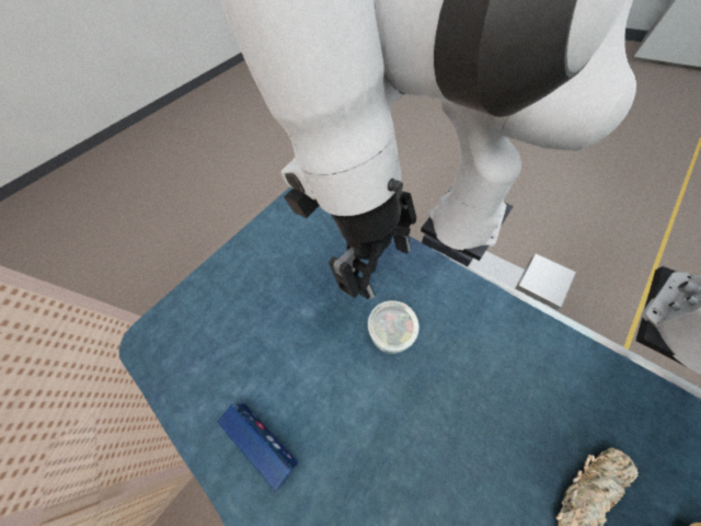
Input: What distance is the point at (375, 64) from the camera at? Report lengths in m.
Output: 0.152m
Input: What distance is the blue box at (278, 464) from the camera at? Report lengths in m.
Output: 0.421m
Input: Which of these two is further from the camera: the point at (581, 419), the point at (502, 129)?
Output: the point at (581, 419)
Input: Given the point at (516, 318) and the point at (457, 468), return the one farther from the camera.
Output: the point at (516, 318)
